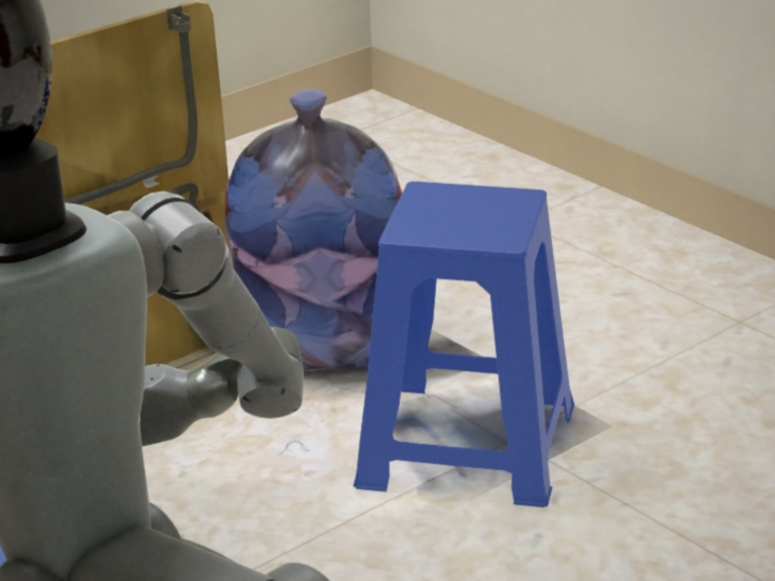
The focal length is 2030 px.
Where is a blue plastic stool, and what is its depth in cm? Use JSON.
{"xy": [454, 233], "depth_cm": 321.3}
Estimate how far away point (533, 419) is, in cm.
325.2
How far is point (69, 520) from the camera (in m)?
2.446
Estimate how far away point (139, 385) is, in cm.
247.5
